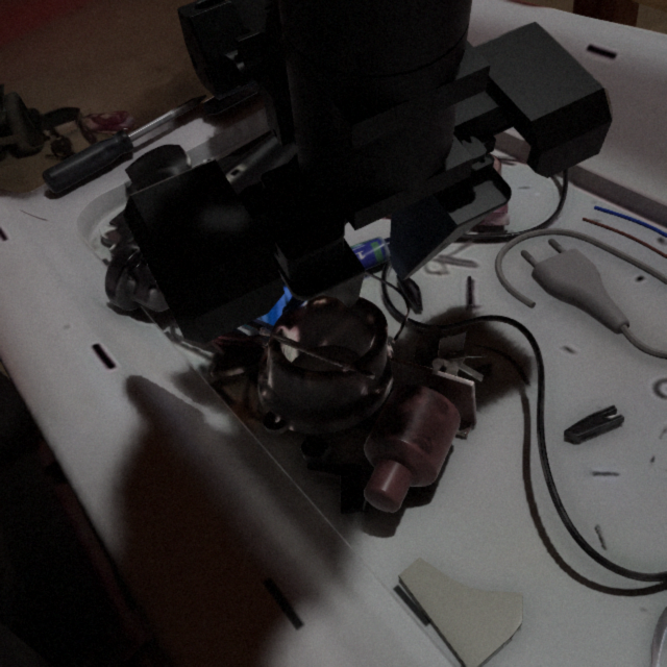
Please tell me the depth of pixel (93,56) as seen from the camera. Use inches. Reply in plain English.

Pixel (93,56) has a depth from the camera of 74.3 inches.

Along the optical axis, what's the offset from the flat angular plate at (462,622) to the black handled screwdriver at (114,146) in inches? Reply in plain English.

Depth-wise, the black handled screwdriver at (114,146) exceeds the flat angular plate at (462,622) by 10.6 inches.

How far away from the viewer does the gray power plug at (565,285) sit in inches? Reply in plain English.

The gray power plug at (565,285) sits 15.2 inches from the camera.

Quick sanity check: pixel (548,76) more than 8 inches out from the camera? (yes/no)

Yes

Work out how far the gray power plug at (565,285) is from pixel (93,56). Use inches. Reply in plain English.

Going straight from the gray power plug at (565,285) to pixel (93,56) covers 71.6 inches.

